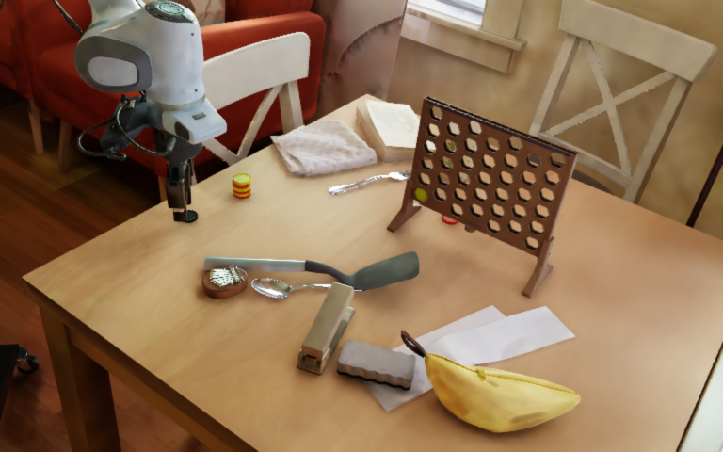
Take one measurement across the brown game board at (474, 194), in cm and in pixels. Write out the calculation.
Physical size ≈ 25.9 cm
Edges: (411, 171), (555, 225)
Apparent size = sqrt((555 - 411)^2 + (225 - 171)^2) = 154 px
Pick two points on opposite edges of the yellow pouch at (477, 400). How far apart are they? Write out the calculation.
Physical size ≈ 7.8 cm
Edges: (470, 423), (489, 368)
Apparent size = sqrt((489 - 470)^2 + (423 - 368)^2) = 58 px
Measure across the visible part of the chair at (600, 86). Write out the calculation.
Physical size ≈ 36.4 cm
Edges: (556, 62), (673, 125)
Apparent size = sqrt((673 - 556)^2 + (125 - 62)^2) = 133 px
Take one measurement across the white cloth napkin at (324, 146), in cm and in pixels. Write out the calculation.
Physical size ≈ 16.9 cm
Edges: (280, 155), (361, 140)
Apparent size = sqrt((361 - 280)^2 + (155 - 140)^2) = 82 px
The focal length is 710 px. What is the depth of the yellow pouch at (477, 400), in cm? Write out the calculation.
Distance = focal length * physical size / apparent size = 710 * 7.8 / 58 = 95.5 cm
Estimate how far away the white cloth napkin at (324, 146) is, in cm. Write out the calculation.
Distance = focal length * physical size / apparent size = 710 * 16.9 / 82 = 146.3 cm
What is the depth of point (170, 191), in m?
1.109
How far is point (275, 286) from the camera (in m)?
1.100
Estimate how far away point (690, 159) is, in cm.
203.8
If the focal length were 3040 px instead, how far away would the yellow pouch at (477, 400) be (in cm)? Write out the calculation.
Distance = focal length * physical size / apparent size = 3040 * 7.8 / 58 = 408.8 cm
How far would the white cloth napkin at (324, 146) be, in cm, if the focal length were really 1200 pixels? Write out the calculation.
Distance = focal length * physical size / apparent size = 1200 * 16.9 / 82 = 247.3 cm
